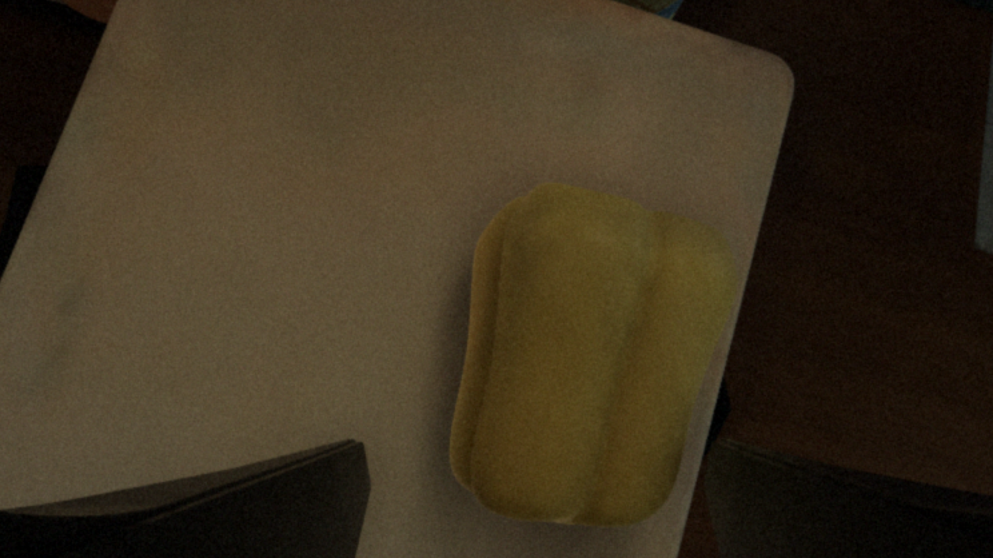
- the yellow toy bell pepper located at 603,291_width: 0.041 m.
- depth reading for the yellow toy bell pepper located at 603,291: 0.113 m.
